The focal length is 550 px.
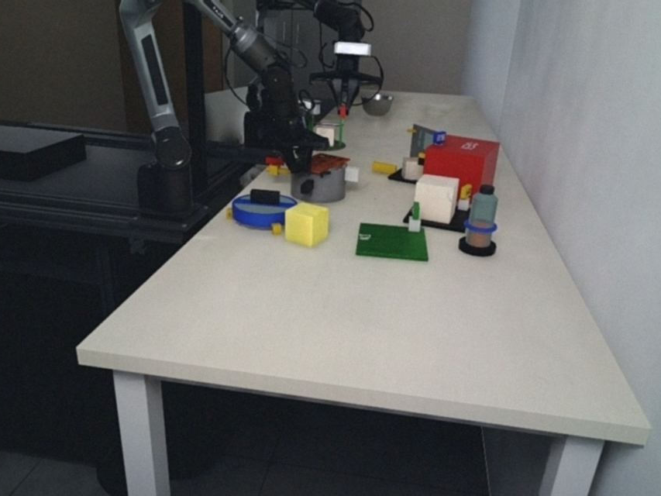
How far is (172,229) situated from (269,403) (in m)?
0.903

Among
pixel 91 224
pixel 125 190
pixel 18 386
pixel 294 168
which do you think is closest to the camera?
pixel 91 224

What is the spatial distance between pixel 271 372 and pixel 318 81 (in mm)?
787

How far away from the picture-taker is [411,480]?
149.1 centimetres

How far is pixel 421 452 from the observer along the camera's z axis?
1.588 meters

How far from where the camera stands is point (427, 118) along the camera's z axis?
2.413 metres

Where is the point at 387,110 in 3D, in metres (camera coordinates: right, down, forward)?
(0.243, -0.590, 2.361)

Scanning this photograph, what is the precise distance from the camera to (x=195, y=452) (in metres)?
1.396

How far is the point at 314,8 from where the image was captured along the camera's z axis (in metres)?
1.340

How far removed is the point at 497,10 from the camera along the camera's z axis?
252.9cm

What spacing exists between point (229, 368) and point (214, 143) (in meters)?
1.123

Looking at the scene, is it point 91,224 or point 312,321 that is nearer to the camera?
point 312,321

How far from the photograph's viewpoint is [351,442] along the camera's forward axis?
63.63 inches

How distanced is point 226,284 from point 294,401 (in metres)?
0.995

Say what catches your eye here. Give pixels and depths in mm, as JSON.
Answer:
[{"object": "grid", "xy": [327, 162], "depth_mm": 1288}, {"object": "flask", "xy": [477, 222], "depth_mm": 1017}, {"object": "large pale wooden cube", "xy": [440, 210], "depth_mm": 1156}, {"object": "lid", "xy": [242, 211], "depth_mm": 1075}, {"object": "yellow cube", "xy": [298, 222], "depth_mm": 1024}]

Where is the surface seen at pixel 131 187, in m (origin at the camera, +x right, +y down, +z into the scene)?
(-0.470, -0.142, 1.323)

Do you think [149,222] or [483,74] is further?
[483,74]

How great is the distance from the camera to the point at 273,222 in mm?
1075
